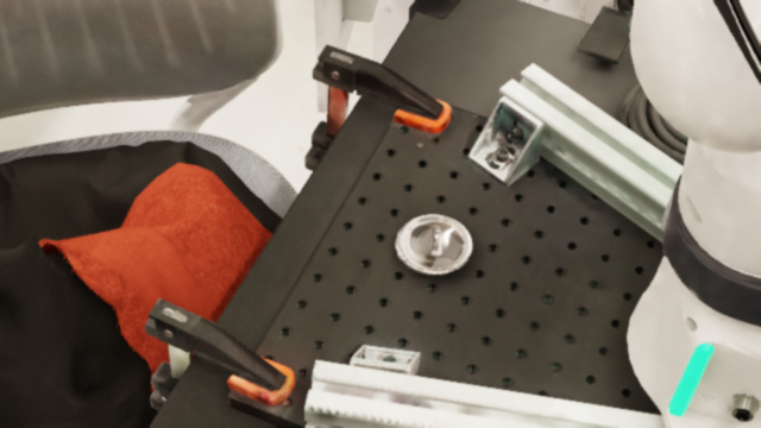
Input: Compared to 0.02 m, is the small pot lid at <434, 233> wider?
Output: Yes
